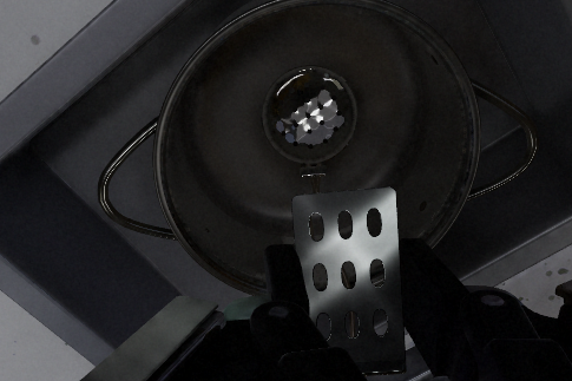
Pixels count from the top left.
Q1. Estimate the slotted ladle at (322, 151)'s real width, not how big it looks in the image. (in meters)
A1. 0.044 m, roughly.

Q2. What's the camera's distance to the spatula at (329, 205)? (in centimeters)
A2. It's about 16.2 cm away.

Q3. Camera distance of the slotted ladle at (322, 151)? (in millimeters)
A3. About 288 mm from the camera.

